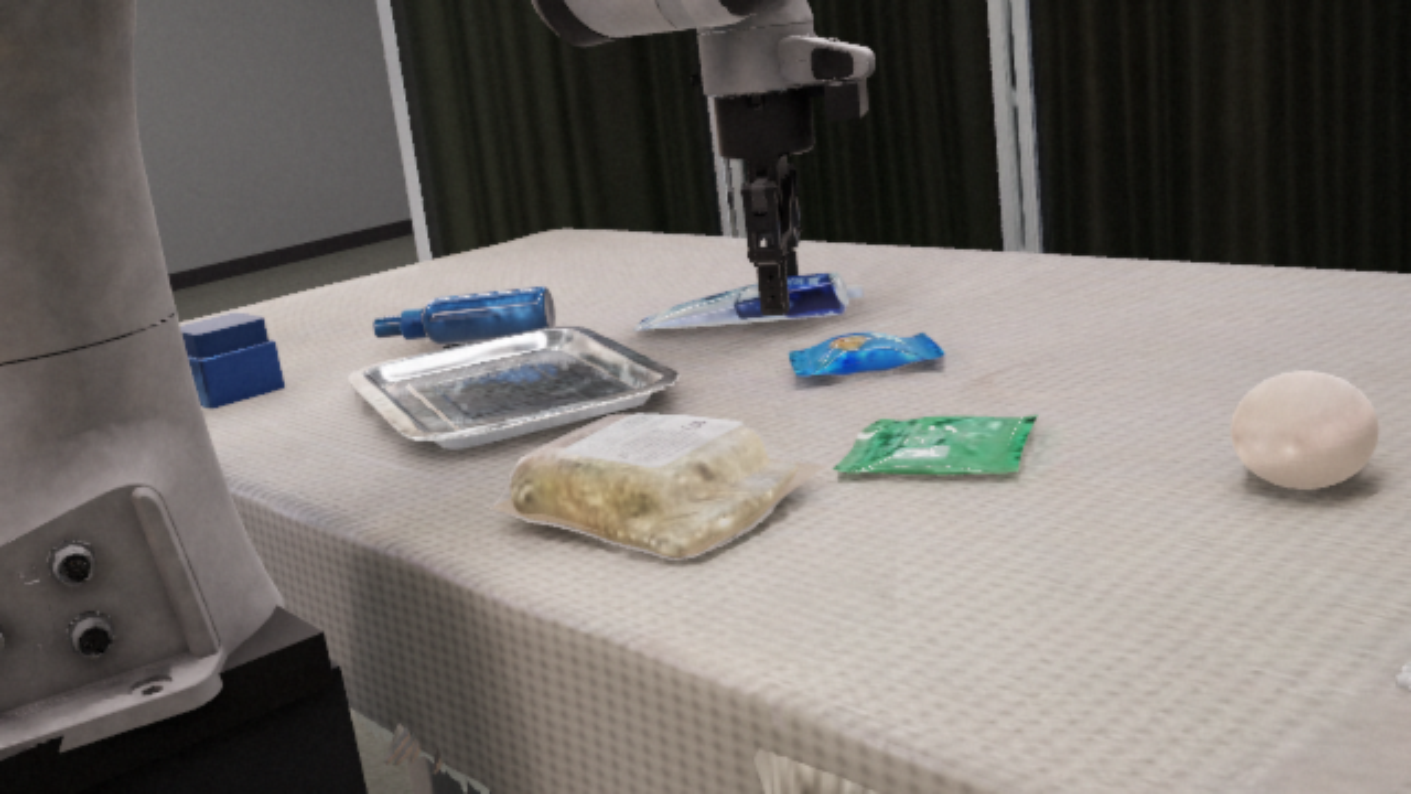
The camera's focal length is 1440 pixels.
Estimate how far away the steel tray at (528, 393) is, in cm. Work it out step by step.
Actual size ≈ 19.1 cm
Opposite edges: (379, 414), (647, 357)
Apparent size = √((647 - 379)² + (414 - 357)²) = 274 px
Distance = focal length · actual size / apparent size = 1440 · 19.1 / 274 = 100.4 cm
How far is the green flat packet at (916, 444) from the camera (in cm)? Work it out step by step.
Actual size ≈ 9.6 cm
Opposite edges: (853, 444), (1025, 444)
Apparent size = 1025 - 853 = 172 px
Distance = focal length · actual size / apparent size = 1440 · 9.6 / 172 = 80.4 cm
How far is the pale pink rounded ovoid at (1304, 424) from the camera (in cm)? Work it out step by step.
Actual size ≈ 5.5 cm
Opposite edges: (1304, 370), (1304, 489)
Apparent size = 489 - 370 = 119 px
Distance = focal length · actual size / apparent size = 1440 · 5.5 / 119 = 66.6 cm
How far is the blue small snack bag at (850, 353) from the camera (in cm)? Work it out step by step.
Actual size ≈ 10.2 cm
Opposite edges: (789, 359), (938, 345)
Apparent size = √((938 - 789)² + (359 - 345)²) = 150 px
Distance = focal length · actual size / apparent size = 1440 · 10.2 / 150 = 97.9 cm
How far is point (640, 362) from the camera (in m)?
1.005
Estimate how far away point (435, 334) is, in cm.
120.2
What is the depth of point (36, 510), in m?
0.544
